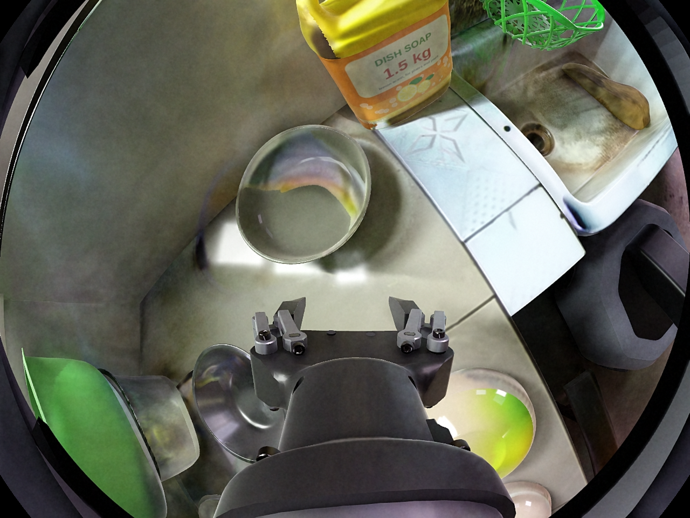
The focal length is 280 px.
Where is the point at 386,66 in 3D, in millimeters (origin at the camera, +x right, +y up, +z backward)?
(42, 194, -236)

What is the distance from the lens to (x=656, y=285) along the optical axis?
0.401 m

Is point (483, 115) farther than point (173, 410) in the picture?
No

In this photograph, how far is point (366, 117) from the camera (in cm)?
31.7

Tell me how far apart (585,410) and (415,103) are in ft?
2.918

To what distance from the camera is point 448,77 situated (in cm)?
29.7

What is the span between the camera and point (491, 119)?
0.305 metres

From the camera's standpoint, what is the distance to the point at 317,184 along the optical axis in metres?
0.350

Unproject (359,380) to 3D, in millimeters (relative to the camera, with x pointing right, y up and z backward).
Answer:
(4, -35, -76)

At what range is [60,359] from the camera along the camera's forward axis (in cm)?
23.9

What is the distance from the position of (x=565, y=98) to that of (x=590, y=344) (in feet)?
2.307

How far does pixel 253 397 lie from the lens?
344 mm

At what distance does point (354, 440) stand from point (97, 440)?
37.2 centimetres

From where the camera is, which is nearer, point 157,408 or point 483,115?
point 483,115

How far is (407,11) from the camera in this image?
0.174 meters

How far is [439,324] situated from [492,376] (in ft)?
0.607

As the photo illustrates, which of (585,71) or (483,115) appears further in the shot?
(585,71)
